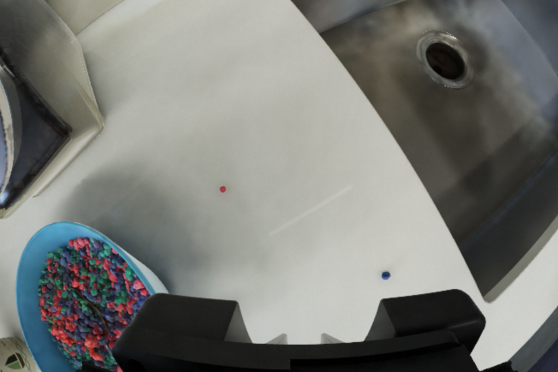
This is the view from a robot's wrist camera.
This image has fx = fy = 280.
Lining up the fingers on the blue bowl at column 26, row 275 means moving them twenty-four centimetres left and one centimetre up.
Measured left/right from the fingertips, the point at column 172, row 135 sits eleven centimetres left.
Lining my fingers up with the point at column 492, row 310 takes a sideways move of eighteen centimetres right.
